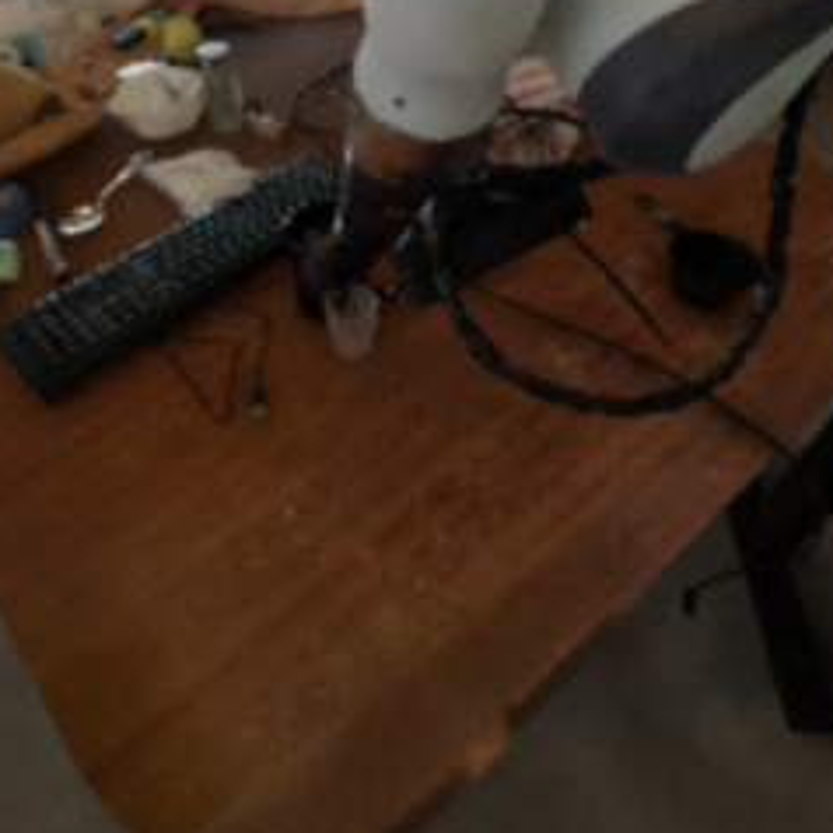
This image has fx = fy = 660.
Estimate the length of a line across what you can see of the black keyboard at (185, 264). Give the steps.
Physical size ≈ 44.0 cm
Endpoints: (16, 370), (335, 171)
Apparent size = √((335 - 16)² + (370 - 171)²) = 376 px
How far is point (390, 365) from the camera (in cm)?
64.9
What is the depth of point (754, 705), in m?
1.152
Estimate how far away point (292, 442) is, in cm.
60.1
